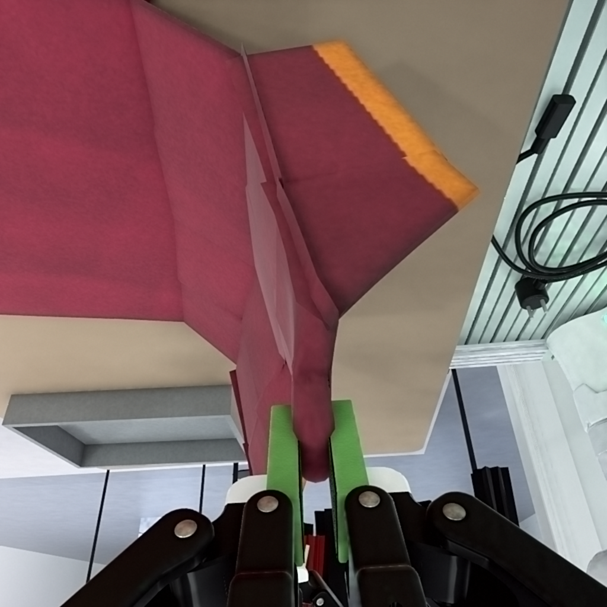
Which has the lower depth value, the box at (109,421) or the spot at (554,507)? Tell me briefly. The box at (109,421) is nearer the lens.
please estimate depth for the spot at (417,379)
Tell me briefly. 0.597 metres from the camera.
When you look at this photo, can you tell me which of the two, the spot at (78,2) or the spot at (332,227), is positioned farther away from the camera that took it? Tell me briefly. It's the spot at (78,2).
